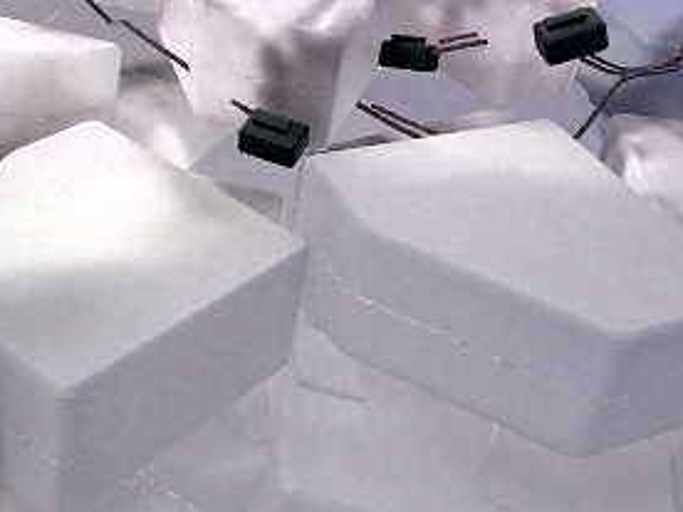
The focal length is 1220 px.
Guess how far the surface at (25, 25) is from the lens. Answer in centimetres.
Approx. 24.6 centimetres.
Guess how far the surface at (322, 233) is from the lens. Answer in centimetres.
Approx. 18.0 centimetres.
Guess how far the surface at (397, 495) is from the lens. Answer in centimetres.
Approx. 18.8 centimetres.
